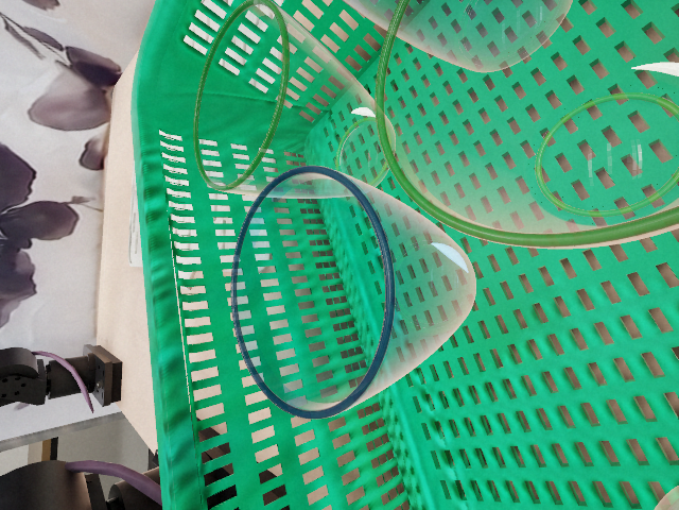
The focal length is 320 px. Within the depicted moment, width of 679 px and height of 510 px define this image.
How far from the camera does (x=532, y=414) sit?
0.123m

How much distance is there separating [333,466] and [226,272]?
0.673 ft

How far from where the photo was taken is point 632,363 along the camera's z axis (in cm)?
10.4

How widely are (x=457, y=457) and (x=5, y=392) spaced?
25.34 inches

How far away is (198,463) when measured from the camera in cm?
12.0

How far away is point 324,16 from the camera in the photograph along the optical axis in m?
0.163

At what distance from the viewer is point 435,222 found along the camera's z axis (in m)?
0.154

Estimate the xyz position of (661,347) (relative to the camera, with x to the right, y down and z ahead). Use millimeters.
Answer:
(99, 29, 100)

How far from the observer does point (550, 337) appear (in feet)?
0.403

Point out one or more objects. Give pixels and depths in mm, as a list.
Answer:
- transparent cup (350, 311): 151 mm
- green basket (159, 99): 180 mm

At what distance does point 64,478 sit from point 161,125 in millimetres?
226

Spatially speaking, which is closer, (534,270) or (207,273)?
(534,270)

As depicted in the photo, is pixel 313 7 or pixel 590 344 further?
pixel 313 7

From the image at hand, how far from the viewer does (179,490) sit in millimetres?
115

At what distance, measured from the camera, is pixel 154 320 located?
0.136 m

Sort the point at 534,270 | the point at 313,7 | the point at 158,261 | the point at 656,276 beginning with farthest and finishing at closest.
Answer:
the point at 313,7, the point at 158,261, the point at 534,270, the point at 656,276

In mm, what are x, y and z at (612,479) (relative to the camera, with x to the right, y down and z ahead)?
(90, 74, 106)
